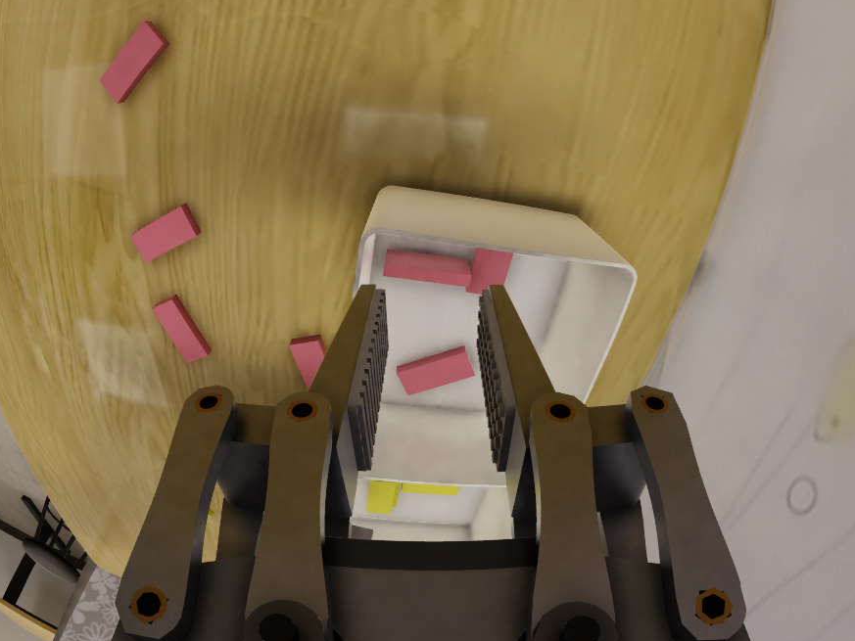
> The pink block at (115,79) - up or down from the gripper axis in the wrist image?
Up.
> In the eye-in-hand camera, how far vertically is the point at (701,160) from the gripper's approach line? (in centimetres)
4 centimeters up.
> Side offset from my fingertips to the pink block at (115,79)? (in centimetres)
18 centimeters left.
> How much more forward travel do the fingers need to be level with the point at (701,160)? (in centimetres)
12 centimeters.
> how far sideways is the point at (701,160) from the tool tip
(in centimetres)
16 centimeters right.
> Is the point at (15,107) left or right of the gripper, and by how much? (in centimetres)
28 centimeters left.
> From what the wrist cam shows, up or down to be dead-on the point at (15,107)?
Up.
